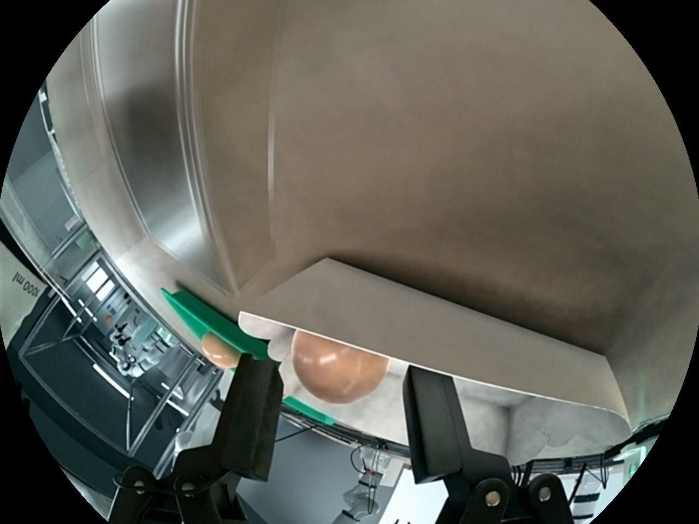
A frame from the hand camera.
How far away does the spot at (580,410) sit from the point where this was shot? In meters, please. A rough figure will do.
Looks like 0.07 m.
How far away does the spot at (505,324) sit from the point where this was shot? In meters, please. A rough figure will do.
Looks like 0.08 m.
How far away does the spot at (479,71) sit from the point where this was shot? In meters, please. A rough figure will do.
Looks like 0.04 m.
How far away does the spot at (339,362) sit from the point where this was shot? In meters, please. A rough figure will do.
Looks like 0.07 m.
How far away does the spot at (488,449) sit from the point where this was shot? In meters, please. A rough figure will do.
Looks like 0.11 m.
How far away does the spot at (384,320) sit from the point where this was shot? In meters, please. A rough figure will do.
Looks like 0.06 m.
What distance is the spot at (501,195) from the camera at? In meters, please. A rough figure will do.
0.05 m from the camera.
